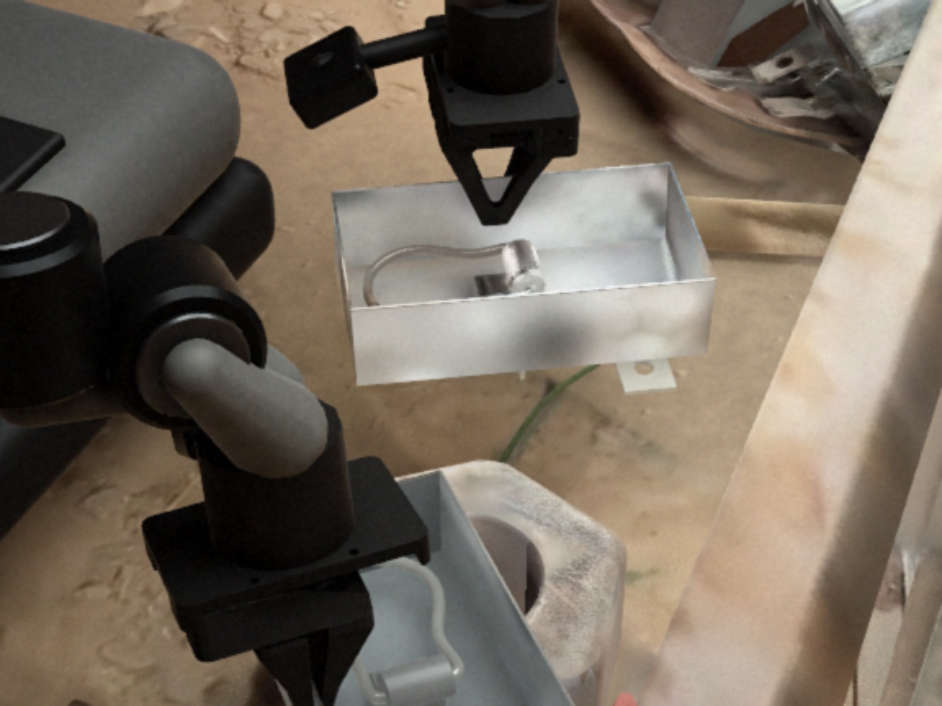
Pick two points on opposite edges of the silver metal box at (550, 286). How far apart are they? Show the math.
Actual size ≈ 19.9 cm
Endpoints: (341, 304), (714, 273)
Size in pixels = √((714 − 341)² + (304 − 273)²) = 374 px
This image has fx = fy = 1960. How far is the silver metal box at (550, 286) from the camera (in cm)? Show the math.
Depth = focal length × actual size ÷ size in pixels = 1960 × 19.9 ÷ 374 = 104.3 cm
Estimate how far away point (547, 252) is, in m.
1.084
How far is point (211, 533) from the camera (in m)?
0.759
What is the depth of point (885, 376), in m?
0.589
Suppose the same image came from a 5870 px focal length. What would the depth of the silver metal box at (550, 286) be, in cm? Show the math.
Depth = focal length × actual size ÷ size in pixels = 5870 × 19.9 ÷ 374 = 312.3 cm
